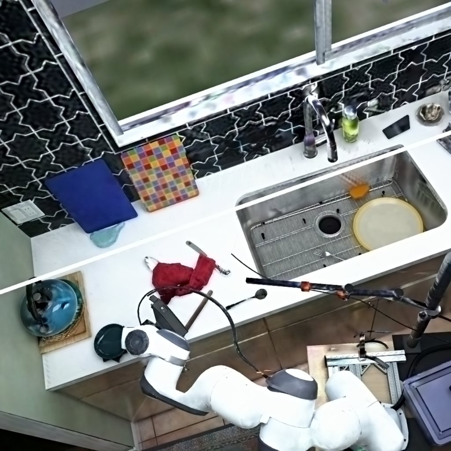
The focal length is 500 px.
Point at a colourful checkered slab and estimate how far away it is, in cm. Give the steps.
Location: (173, 183)
Edges: (133, 184), (188, 163)
Span in the image = sqrt((188 - 133)^2 + (184 - 163)^2) = 59 px
True span ≈ 22.7 cm
Depth = focal length * true span / span in the image = 500 * 22.7 / 59 = 192.4 cm
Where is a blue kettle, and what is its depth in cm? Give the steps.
Location: (50, 321)
Edges: (19, 307), (77, 307)
Span in the image = 77 - 19 = 58 px
True span ≈ 19.6 cm
Depth = focal length * true span / span in the image = 500 * 19.6 / 58 = 169.0 cm
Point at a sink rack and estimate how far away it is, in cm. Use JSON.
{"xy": [324, 266], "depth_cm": 204.0}
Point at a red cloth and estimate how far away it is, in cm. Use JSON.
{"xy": [193, 282], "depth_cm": 183.0}
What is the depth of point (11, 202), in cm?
189.7
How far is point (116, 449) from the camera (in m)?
2.357
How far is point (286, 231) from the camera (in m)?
2.186
